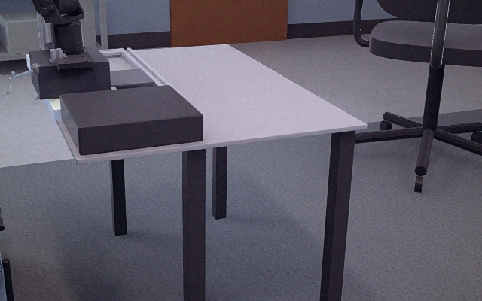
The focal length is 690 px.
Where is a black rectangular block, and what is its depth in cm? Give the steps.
Location: (117, 130)
Edge pixels: (64, 125), (202, 113)
Size in the image = √((202 - 64)² + (125 - 113)²) = 139 px
True size ≈ 24.7 cm
Depth = focal length · true size / size in the image = 690 · 24.7 / 139 = 122.6 cm
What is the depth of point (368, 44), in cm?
249.2
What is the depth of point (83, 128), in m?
1.126
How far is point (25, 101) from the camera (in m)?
3.198
